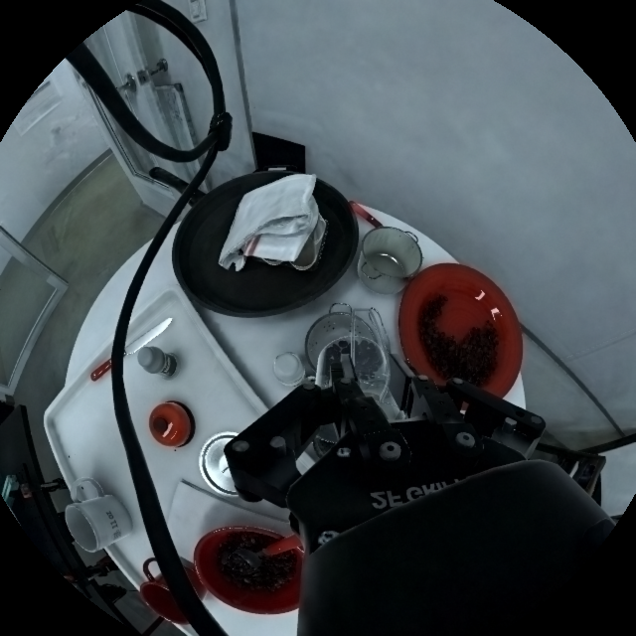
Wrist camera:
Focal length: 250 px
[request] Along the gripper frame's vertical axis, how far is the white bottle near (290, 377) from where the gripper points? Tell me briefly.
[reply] Move the gripper 6.1 centimetres down.
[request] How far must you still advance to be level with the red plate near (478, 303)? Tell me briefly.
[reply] Around 24.1 centimetres to go.
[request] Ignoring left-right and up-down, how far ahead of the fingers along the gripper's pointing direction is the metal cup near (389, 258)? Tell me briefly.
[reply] 28.6 centimetres more.
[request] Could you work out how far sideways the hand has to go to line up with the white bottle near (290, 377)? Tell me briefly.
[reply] About 6.6 centimetres to the left.
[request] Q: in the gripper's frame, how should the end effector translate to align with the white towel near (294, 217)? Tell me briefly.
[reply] Translate 6.7 centimetres to the left and 13.3 centimetres up.
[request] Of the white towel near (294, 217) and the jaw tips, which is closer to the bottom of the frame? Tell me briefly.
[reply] The jaw tips are closer to the bottom edge than the white towel near (294, 217).
